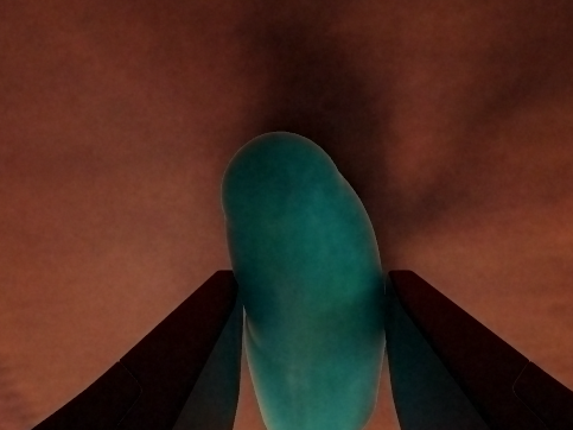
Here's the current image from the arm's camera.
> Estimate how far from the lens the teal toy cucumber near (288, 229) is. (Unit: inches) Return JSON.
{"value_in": 3.8}
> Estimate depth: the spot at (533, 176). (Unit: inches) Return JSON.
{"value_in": 4.4}
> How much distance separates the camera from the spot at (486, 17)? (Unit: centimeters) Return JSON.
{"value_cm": 9.9}
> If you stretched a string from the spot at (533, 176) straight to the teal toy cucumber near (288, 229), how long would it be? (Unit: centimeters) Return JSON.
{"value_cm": 4.3}
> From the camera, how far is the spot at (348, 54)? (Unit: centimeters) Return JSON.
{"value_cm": 10.5}
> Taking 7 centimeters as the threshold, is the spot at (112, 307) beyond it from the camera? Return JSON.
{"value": true}
